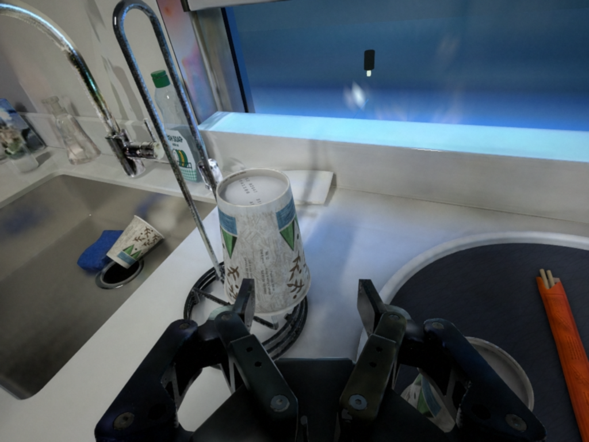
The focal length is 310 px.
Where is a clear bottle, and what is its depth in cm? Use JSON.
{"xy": [77, 147], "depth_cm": 82.6}
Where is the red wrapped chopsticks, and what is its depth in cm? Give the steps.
Pixel: (558, 317)
Edge pixels: (559, 357), (584, 349)
Apparent span = √((584 - 559)² + (357 - 349)²) = 26 px
Physical span ≈ 2.7 cm
Distance = focal length · physical span / apparent span = 310 · 2.7 / 26 = 32.2 cm
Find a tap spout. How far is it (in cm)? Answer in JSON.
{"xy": [34, 19], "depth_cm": 51.7}
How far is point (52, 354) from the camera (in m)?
0.60
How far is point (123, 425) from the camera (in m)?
0.10
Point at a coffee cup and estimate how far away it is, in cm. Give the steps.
Pixel: (133, 235)
Edge pixels: (121, 265), (150, 225)
Apparent span = √((150 - 121)² + (265 - 225)²) = 49 px
Physical span ≈ 11.5 cm
Distance = focal length · physical span / apparent span = 310 · 11.5 / 49 = 72.8 cm
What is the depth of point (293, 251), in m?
0.26
